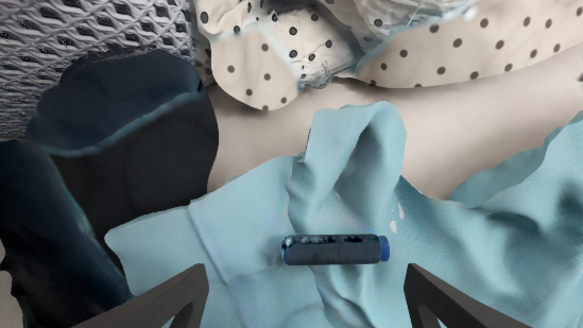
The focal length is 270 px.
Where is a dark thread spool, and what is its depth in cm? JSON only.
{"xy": [371, 244], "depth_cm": 15.3}
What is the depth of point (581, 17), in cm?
16.2
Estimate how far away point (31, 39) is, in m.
0.141
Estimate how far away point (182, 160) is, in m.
0.192
